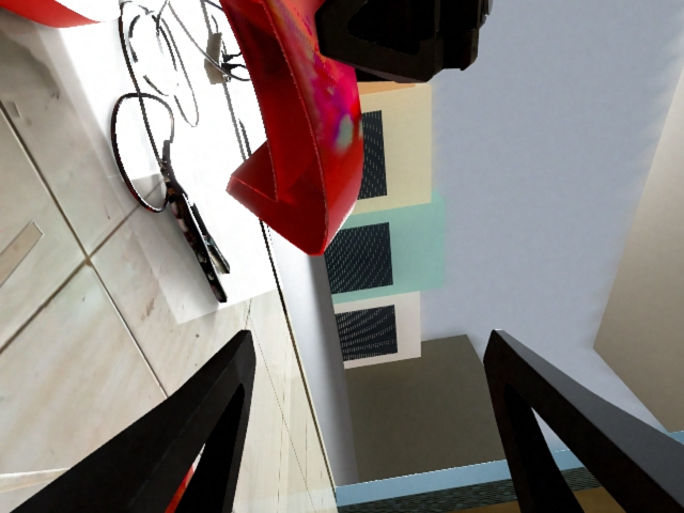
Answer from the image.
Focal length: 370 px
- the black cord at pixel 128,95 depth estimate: 18.3 inches
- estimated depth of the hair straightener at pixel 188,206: 21.6 inches
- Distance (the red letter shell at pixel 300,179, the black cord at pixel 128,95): 13.9 inches
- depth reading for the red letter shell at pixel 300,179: 9.9 inches
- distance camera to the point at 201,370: 3.4 inches
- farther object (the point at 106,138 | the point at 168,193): the point at 168,193
